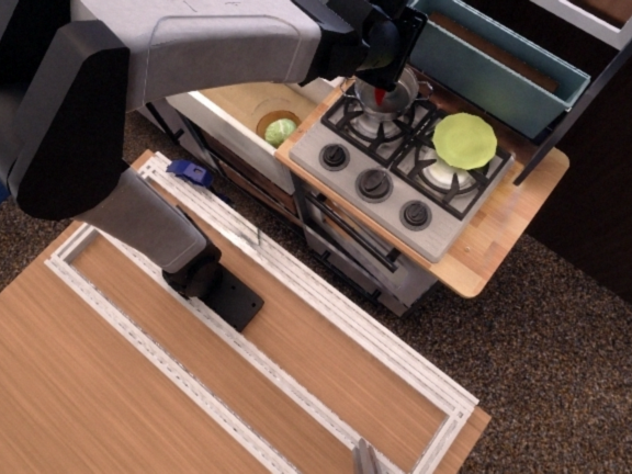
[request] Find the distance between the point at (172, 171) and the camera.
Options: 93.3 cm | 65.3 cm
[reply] 65.3 cm
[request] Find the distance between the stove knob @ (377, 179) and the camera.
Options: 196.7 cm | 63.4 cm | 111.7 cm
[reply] 63.4 cm
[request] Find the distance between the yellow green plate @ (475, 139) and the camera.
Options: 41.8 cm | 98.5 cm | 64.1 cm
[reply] 64.1 cm
